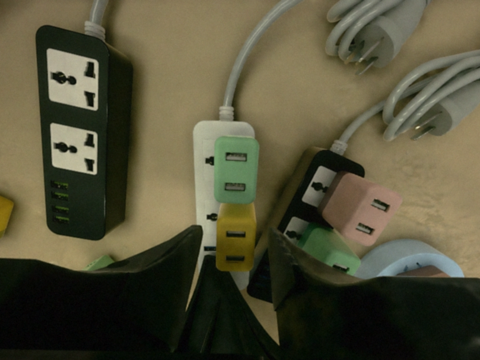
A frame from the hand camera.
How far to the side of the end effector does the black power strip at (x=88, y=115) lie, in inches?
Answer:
4.3 left
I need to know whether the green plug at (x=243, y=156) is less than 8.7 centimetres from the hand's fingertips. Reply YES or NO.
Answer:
YES.
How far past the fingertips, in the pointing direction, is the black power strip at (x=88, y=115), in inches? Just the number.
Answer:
2.3
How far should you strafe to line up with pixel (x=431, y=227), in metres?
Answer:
0.215 right
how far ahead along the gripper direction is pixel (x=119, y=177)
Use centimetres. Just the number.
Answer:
4.8
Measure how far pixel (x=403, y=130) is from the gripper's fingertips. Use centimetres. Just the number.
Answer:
16.0
